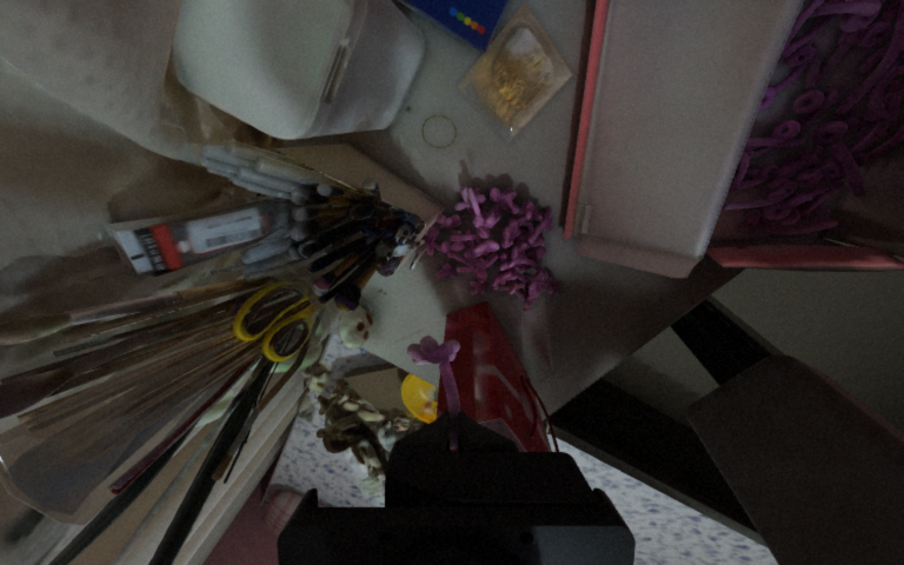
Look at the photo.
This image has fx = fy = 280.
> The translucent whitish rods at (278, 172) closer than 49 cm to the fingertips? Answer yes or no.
Yes.
